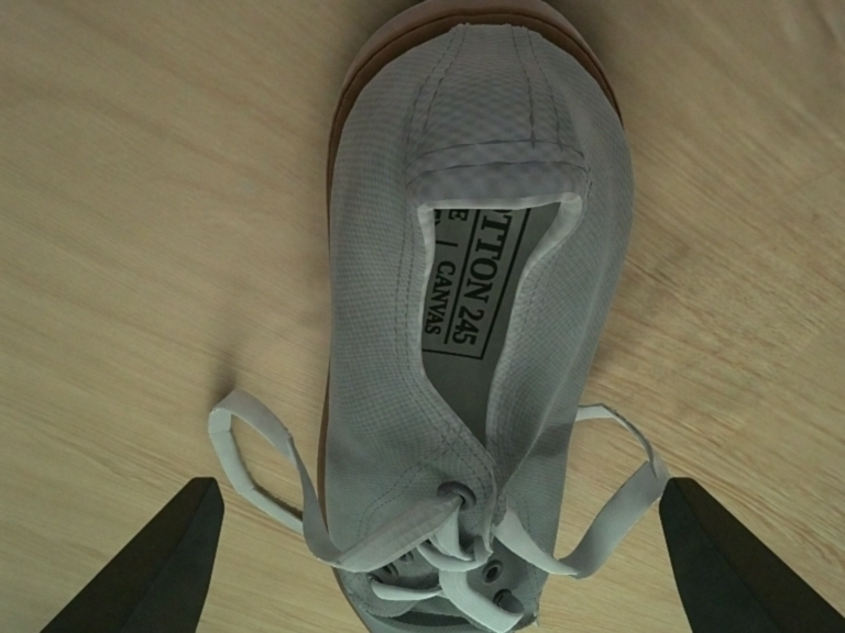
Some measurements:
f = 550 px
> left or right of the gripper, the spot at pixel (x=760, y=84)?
right
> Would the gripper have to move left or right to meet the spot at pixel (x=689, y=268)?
right
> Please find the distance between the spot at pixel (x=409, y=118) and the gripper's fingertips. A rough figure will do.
7 centimetres
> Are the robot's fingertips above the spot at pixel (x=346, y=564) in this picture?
yes
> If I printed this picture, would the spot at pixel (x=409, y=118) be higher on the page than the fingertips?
yes
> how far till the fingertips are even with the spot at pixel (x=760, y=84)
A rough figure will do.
7 centimetres
